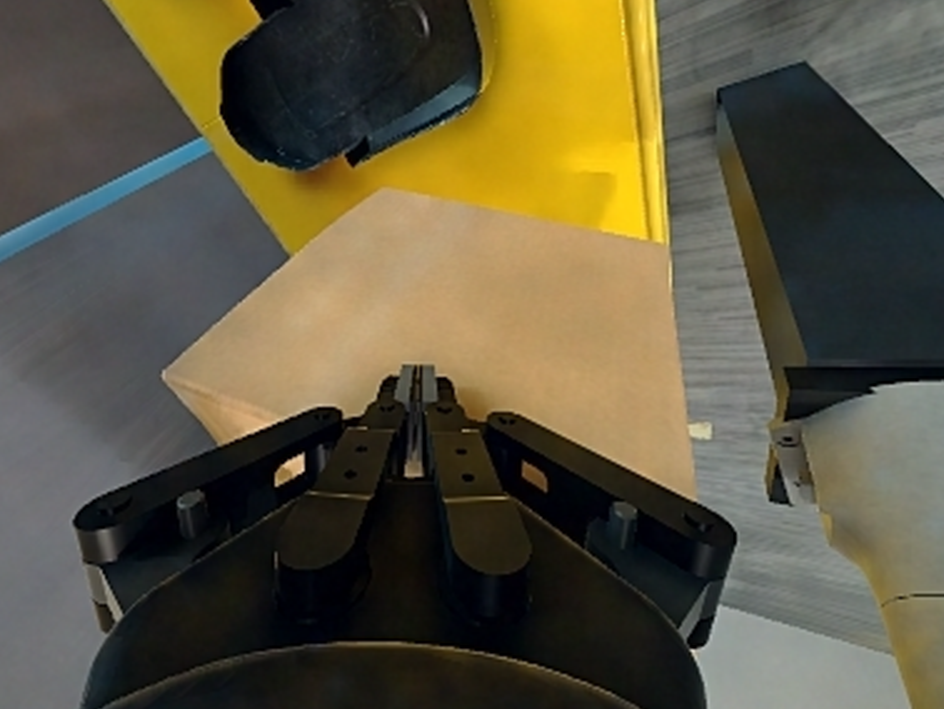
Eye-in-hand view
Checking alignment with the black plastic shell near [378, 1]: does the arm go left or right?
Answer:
left
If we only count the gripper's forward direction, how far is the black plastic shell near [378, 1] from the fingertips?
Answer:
219 millimeters
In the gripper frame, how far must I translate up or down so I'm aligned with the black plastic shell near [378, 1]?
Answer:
243 millimeters up
